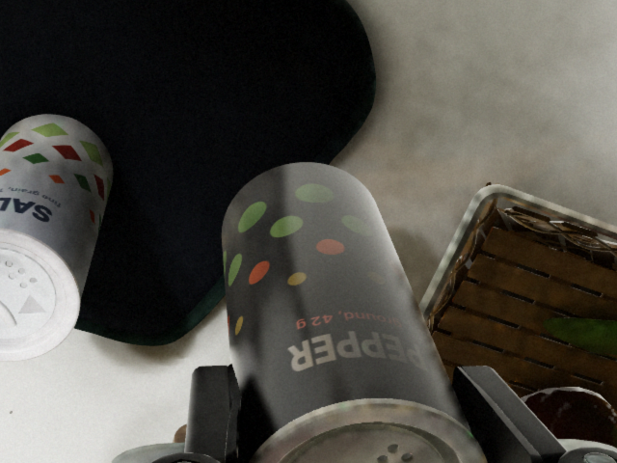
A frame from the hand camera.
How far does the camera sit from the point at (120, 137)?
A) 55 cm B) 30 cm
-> B
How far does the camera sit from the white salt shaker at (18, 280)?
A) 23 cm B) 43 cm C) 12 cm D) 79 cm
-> A
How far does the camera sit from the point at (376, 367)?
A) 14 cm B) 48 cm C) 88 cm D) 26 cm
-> A
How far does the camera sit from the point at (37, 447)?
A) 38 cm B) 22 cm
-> A
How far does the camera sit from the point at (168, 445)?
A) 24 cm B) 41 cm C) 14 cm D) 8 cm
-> C
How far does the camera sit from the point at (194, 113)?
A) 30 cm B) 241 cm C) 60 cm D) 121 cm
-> A
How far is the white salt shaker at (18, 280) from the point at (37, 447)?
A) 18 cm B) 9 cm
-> A
